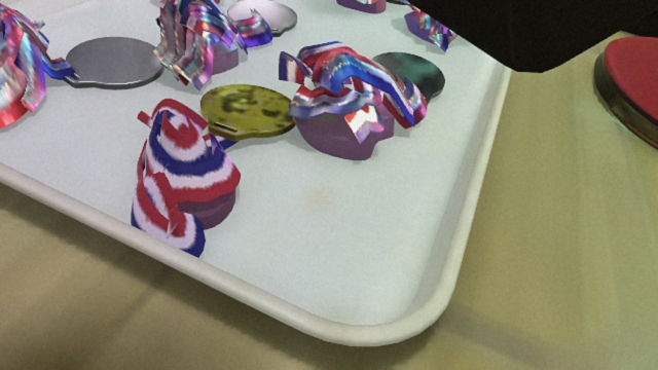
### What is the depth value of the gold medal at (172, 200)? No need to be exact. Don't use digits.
thirteen centimetres

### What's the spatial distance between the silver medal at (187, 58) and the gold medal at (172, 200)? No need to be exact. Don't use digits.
nine centimetres

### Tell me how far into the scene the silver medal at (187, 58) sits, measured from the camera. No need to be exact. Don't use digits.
twenty centimetres

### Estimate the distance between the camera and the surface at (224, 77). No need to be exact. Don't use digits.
twenty-one centimetres

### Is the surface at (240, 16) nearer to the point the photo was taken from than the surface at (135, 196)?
nope

